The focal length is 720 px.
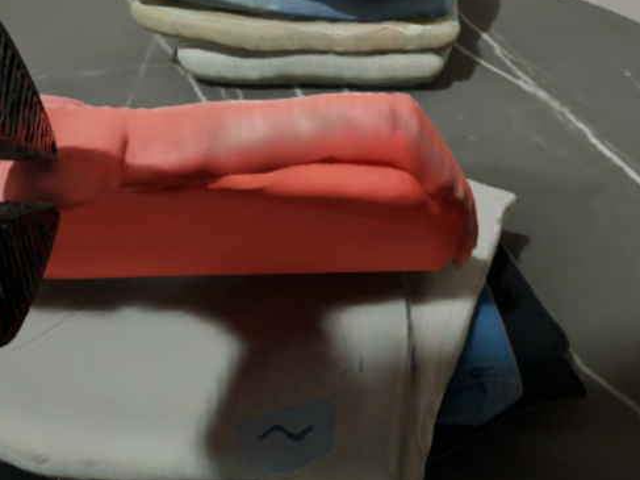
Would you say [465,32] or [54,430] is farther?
[465,32]

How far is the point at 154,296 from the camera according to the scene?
342 mm

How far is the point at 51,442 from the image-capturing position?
276 mm

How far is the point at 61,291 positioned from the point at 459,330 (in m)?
0.182

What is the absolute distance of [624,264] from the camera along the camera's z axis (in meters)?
0.450

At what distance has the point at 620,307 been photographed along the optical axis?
42.3 cm

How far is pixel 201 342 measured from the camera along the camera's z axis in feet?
1.030

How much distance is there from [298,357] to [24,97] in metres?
0.175

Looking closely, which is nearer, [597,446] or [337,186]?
[337,186]

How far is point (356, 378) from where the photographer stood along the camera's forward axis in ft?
0.990

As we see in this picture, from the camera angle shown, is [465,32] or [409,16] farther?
[465,32]

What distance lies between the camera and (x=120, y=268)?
1.025ft

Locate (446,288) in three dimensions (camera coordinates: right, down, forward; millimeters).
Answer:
(61, 23, 344)

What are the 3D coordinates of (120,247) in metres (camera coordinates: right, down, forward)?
(-0.077, 0.003, 0.284)

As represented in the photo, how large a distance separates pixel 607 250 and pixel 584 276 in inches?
1.28

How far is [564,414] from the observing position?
0.368 m

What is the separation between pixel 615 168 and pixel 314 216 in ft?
1.175

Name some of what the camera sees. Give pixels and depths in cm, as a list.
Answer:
- tan folded trousers (237, 34): 58.9 cm
